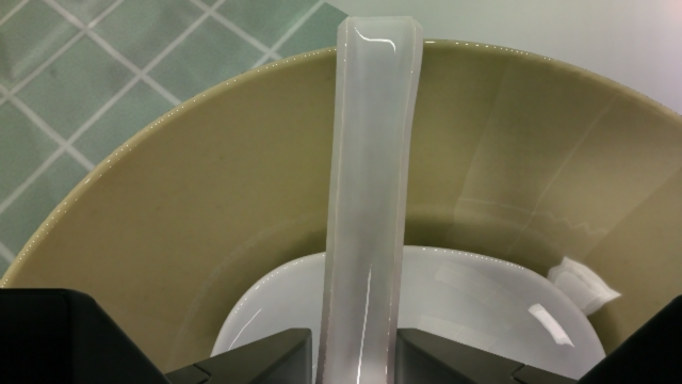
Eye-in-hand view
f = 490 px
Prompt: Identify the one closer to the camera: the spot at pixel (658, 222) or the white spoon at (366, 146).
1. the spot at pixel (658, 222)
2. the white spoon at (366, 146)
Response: 2

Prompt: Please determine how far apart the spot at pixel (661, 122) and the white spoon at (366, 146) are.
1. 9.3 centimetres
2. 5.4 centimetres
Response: 1

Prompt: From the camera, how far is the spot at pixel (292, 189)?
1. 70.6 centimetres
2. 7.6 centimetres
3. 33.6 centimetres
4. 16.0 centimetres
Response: 4

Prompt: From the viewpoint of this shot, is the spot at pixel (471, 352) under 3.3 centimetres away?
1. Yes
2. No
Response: 2

